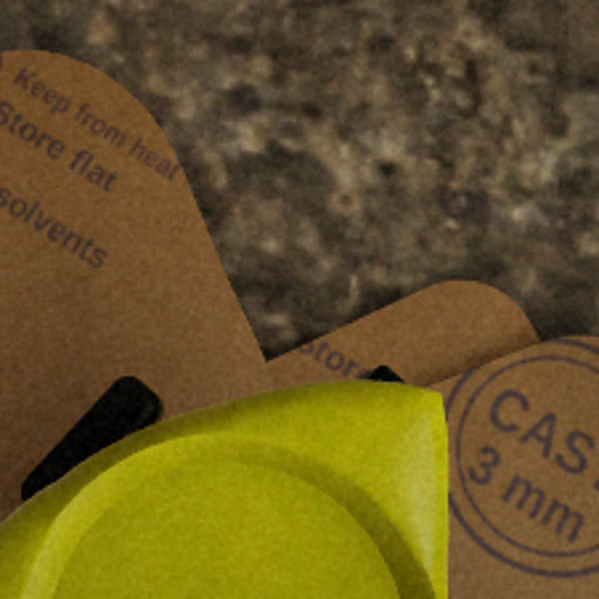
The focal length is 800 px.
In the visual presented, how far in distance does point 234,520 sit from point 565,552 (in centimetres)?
10.6

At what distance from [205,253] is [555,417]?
0.290 ft

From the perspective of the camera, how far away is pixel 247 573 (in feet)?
0.345

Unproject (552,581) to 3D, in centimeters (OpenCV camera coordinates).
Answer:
(5.5, 6.3, 18.2)

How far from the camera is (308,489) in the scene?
108 millimetres

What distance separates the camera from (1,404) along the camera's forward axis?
0.173 meters

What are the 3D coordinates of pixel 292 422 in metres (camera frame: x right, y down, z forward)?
(-0.001, 0.017, 0.107)

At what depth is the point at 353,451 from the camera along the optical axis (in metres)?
0.107

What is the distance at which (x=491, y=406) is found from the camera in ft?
0.613

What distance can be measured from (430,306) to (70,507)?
0.112m

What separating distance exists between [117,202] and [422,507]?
0.110m

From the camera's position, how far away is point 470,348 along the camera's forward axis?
0.630 feet

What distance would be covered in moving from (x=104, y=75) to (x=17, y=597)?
13.0 centimetres

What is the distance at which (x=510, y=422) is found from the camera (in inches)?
7.35

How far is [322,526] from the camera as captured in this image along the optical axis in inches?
4.24

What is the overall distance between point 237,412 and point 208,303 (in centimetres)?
7.8

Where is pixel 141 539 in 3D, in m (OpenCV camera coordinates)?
(-0.021, 0.032, 0.104)

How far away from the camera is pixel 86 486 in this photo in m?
0.102
